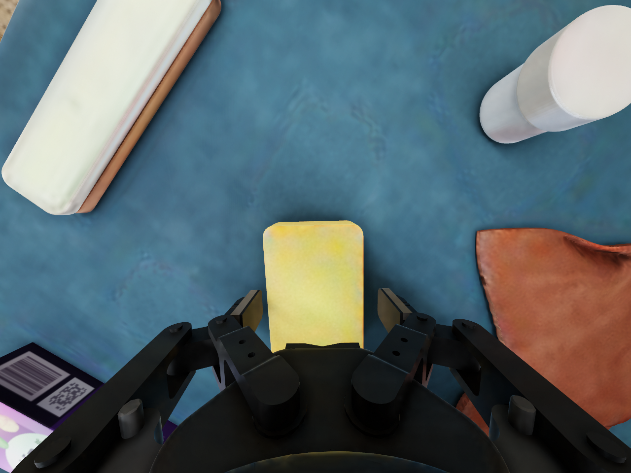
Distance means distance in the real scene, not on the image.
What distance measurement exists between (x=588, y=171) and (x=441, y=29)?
0.529ft

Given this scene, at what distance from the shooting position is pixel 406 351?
68mm

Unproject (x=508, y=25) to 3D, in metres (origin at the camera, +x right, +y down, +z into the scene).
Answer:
(0.141, -0.155, 0.141)

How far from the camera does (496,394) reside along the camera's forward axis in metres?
0.066

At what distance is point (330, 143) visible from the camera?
0.501 ft

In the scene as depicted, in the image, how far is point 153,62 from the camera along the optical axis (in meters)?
0.127

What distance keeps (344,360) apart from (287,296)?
0.239 ft

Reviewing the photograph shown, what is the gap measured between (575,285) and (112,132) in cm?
36.4

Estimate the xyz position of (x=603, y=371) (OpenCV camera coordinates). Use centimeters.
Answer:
(24.1, 11.3, 16.2)

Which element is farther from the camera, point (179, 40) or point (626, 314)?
point (626, 314)

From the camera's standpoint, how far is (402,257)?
16.5 centimetres

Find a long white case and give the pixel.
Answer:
(51, 165)

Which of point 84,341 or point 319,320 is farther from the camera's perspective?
point 84,341

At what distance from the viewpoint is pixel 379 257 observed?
6.49 inches

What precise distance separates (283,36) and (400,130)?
0.112m

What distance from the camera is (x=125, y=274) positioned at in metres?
0.168

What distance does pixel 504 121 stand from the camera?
133 mm
